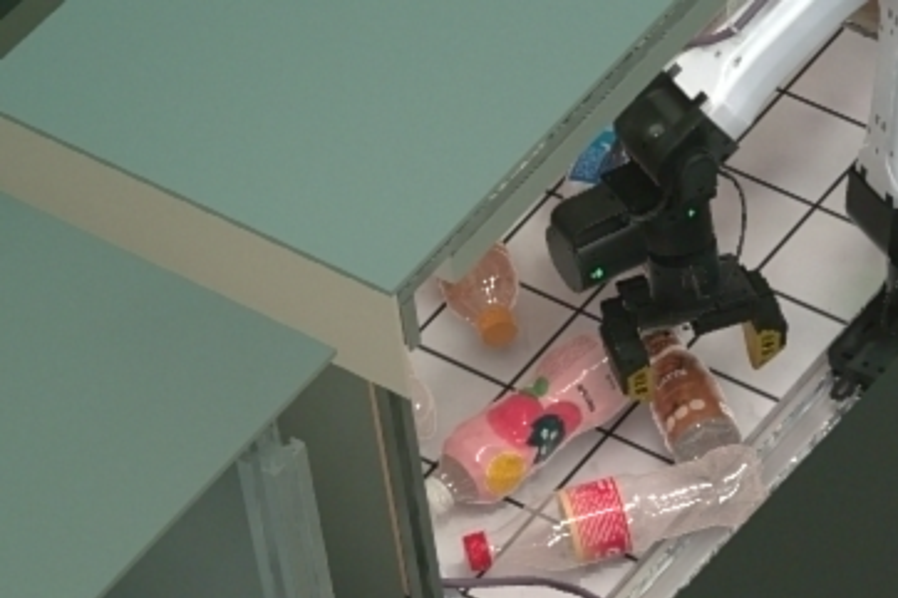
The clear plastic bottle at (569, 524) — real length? 0.22m, roughly.
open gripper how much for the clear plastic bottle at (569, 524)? Looks like 0.06m.
